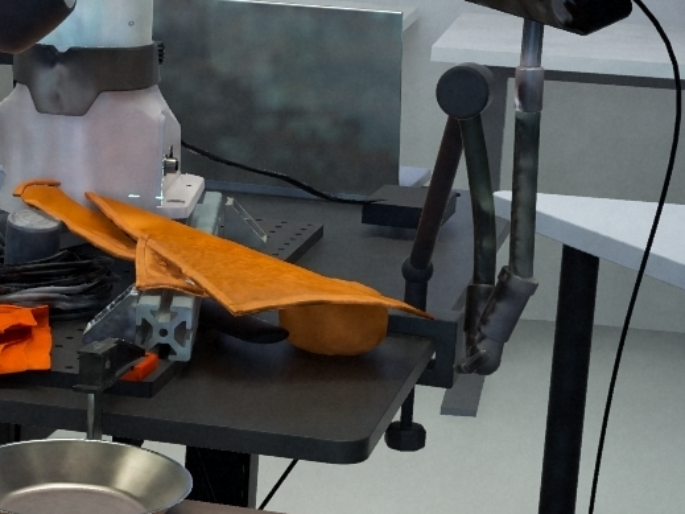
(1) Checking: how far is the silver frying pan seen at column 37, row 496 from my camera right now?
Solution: 1.09 m
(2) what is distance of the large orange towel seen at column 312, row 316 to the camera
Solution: 1.41 m
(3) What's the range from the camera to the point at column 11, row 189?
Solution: 1.54 m
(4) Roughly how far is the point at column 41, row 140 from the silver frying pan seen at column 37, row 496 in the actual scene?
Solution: 0.49 m
